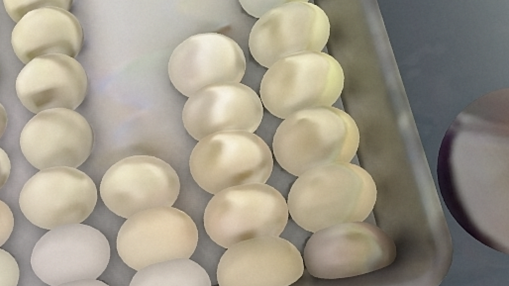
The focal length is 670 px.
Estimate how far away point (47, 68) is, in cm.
42.1
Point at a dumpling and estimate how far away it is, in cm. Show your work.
Position in the image: (77, 195)
Endpoints: (19, 205), (95, 188)
Span in the image = √((95 − 19)² + (205 − 188)²) = 78 px
Actual span ≈ 4.7 cm
Distance from the camera = focal length × actual span ÷ span in the image = 670 × 4.7 ÷ 78 = 40.4 cm
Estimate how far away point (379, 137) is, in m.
0.357
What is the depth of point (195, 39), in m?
0.397
